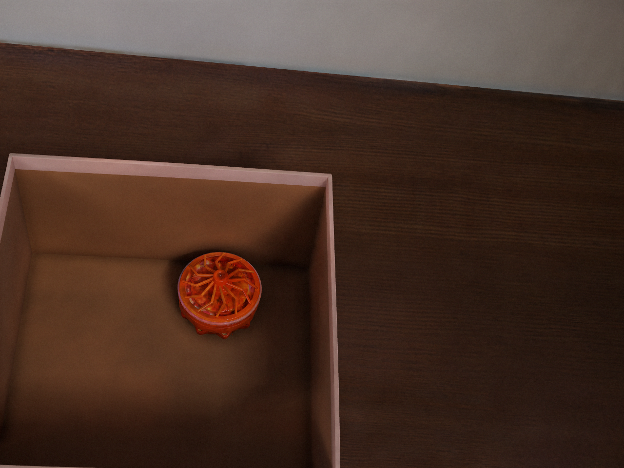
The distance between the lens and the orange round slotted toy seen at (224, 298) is 0.611 metres.
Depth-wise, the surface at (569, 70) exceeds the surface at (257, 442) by 0.167 metres.
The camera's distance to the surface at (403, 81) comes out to 0.772 metres.
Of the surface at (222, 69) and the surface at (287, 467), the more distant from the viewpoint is the surface at (222, 69).
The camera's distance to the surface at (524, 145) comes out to 0.750 metres.
